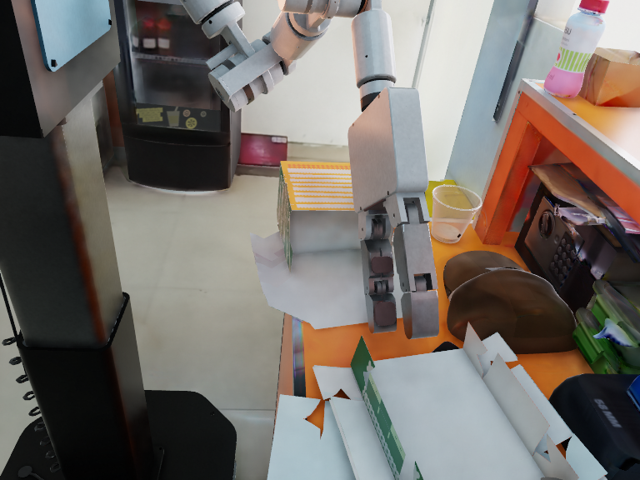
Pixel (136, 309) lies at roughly 1939 millimetres from the camera.
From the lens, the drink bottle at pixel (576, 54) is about 735 millimetres away.
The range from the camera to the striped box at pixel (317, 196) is 809 millimetres.
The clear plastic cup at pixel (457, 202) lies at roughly 974 millimetres from the camera.
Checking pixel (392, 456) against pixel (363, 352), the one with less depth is pixel (392, 456).
